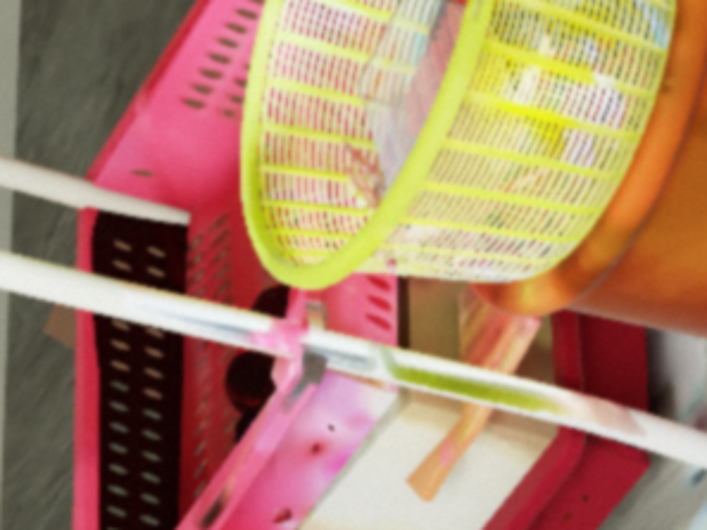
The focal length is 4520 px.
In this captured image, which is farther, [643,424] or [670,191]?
[643,424]

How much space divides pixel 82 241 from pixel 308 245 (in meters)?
0.67

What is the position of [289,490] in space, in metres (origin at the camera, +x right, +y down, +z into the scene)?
(-0.051, 0.179, 3.571)

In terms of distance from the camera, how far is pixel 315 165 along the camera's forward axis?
11.264ft

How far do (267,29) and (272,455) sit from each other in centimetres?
33.7

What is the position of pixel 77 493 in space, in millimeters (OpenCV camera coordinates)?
(-234, 194, 3823)

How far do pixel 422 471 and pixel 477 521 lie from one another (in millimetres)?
99

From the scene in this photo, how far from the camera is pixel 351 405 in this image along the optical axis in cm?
349.6

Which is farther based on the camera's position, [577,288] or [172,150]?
[172,150]

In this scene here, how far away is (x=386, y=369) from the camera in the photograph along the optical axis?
3442 mm

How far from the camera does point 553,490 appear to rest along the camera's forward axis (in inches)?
139.00

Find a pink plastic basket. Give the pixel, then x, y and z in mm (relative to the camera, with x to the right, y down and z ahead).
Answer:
(417, 364), at (49, 76, 3450)

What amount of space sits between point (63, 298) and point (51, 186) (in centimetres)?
64.4

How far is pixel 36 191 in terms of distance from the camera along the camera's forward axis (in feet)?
13.09

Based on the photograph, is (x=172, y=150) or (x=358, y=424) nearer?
(x=358, y=424)

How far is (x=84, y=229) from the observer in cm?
399.3

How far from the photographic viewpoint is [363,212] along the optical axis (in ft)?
11.19

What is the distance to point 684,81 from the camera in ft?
10.46
